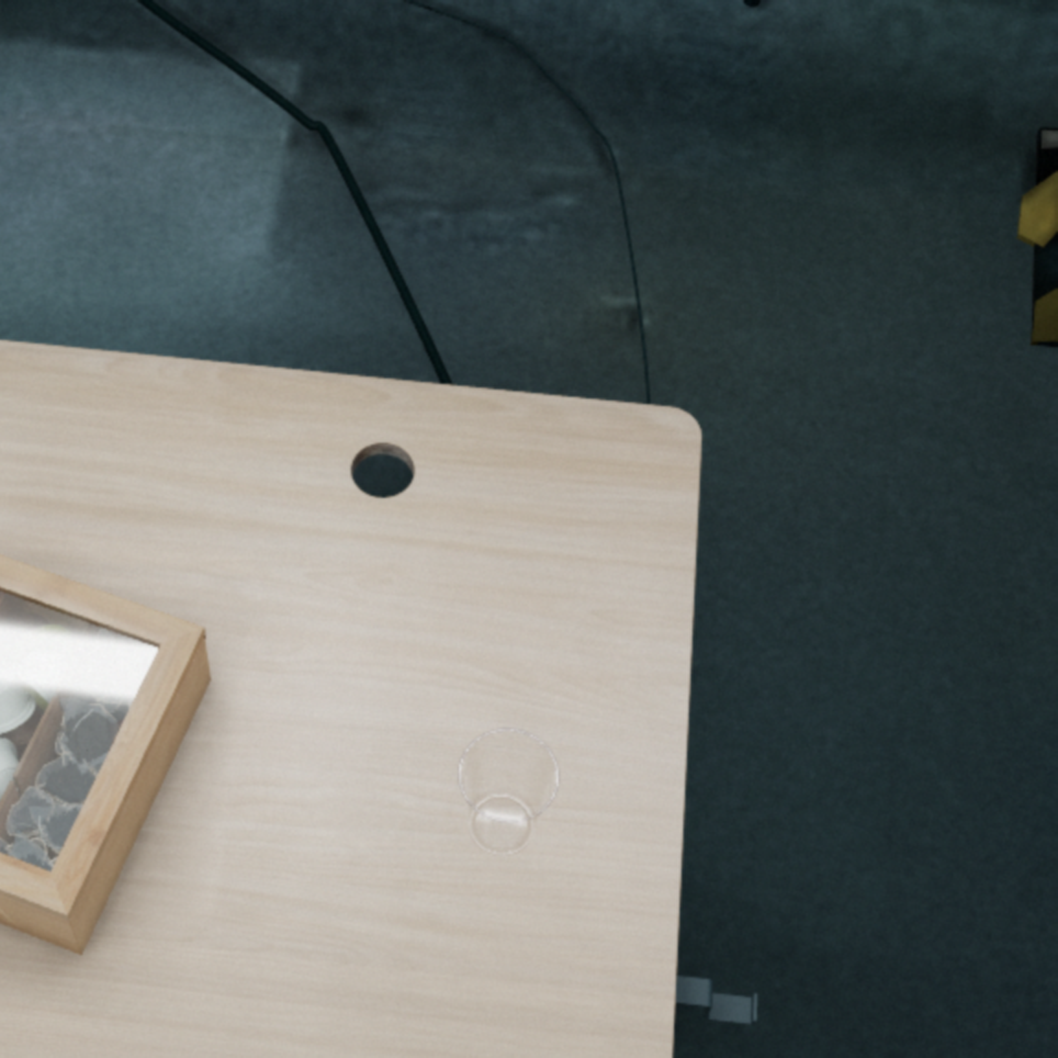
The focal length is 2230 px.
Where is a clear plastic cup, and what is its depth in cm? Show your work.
Pixel: (517, 766)
Endpoints: (459, 765), (543, 811)
Apparent size = √((543 − 459)² + (811 − 765)²) = 96 px
True size ≈ 6.5 cm
Distance from the camera = focal length × true size / apparent size = 2230 × 6.5 / 96 = 151.0 cm
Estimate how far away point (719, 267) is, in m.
2.654
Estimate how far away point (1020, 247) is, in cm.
266.6
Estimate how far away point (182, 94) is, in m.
2.784
